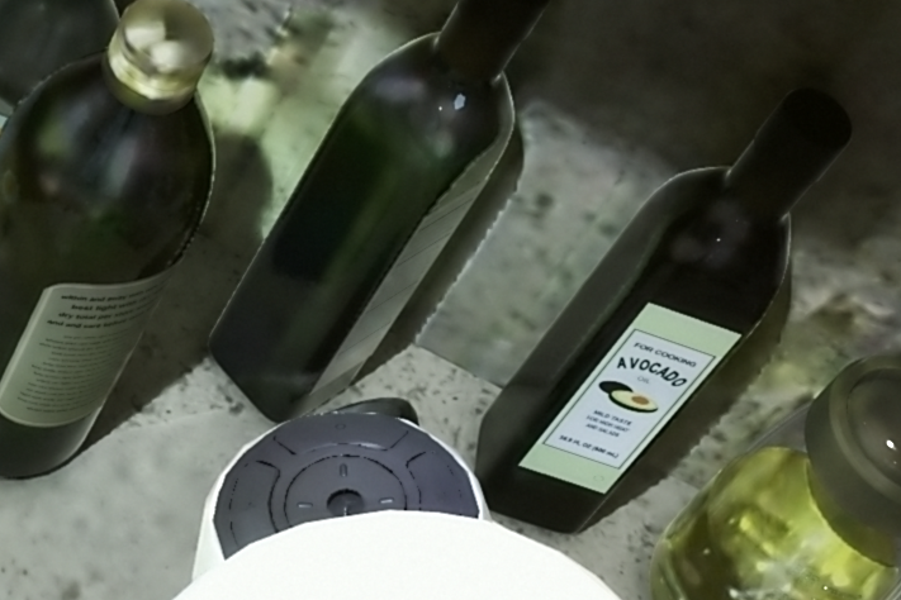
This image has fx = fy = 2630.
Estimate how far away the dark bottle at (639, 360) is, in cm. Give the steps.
Physical size: about 7.0 cm
Endpoints: (566, 305), (692, 401)
Size in the image = sqrt((692 - 566)^2 + (401 - 305)^2) = 158 px
Distance = focal length * physical size / size in the image = 2630 * 7.0 / 158 = 116.5 cm
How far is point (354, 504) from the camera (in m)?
0.691
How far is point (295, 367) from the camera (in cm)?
112.0
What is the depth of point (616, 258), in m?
1.077
